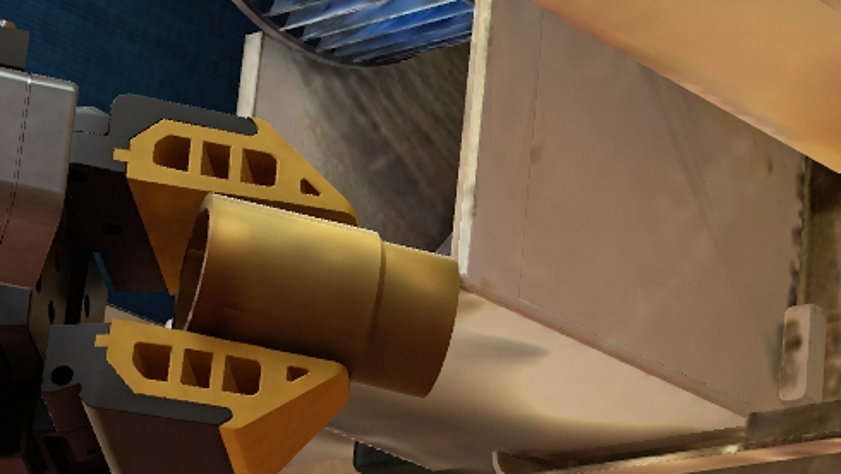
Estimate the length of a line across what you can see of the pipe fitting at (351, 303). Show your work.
Real span ≈ 7.6 cm
Opposite edges: (185, 254), (451, 333)
Apparent span = sqrt((451 - 185)^2 + (333 - 254)^2) = 277 px
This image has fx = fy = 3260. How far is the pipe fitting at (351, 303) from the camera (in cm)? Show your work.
Distance = focal length * real span / apparent span = 3260 * 7.6 / 277 = 89.4 cm
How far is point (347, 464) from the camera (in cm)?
220.7
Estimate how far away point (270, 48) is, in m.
1.06
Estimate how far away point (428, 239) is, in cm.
110.6
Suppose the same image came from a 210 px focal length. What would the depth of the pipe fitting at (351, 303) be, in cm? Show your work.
Distance = focal length * real span / apparent span = 210 * 7.6 / 277 = 5.8 cm
